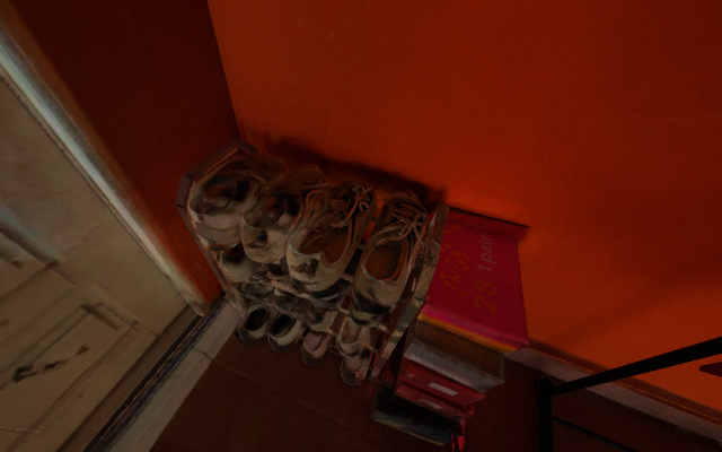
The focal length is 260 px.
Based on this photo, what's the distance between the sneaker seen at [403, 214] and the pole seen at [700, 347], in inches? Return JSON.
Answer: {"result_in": 22.7}
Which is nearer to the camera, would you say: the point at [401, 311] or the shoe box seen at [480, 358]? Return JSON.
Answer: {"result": "shoe box seen at [480, 358]"}
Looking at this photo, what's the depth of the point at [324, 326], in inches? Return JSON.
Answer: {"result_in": 27.7}
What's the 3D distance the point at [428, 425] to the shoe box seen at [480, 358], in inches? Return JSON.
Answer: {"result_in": 13.2}
